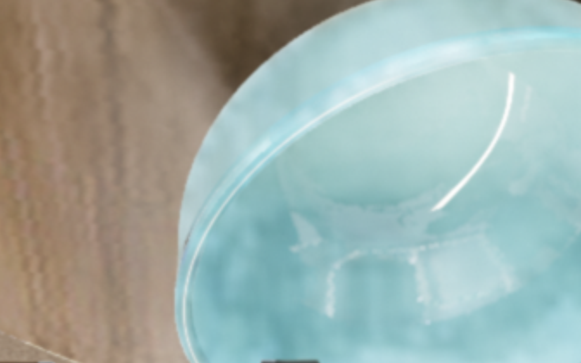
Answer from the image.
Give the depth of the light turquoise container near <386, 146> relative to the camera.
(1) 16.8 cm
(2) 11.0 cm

(1)

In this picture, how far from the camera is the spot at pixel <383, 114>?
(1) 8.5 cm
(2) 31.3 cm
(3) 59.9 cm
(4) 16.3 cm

(4)

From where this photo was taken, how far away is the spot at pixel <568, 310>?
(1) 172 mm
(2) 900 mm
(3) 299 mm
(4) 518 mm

(1)

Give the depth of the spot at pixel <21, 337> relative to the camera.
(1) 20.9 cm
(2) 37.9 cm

(1)

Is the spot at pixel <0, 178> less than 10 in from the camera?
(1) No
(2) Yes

(2)

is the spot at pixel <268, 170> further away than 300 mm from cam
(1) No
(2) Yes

(1)

